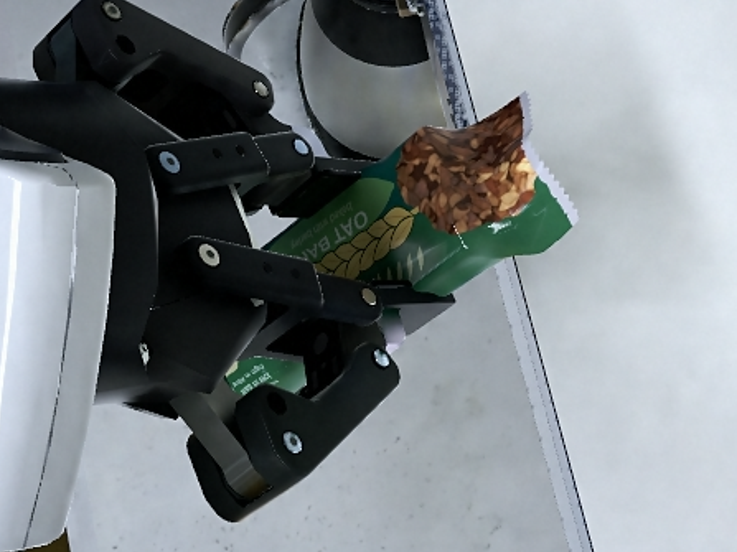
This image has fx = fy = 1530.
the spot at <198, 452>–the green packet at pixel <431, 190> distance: 0.103 m
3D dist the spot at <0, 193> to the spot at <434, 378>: 0.918 m
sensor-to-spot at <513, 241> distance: 0.411 m
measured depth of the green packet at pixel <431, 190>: 0.416 m
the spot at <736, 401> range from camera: 0.471 m
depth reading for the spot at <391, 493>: 1.118 m
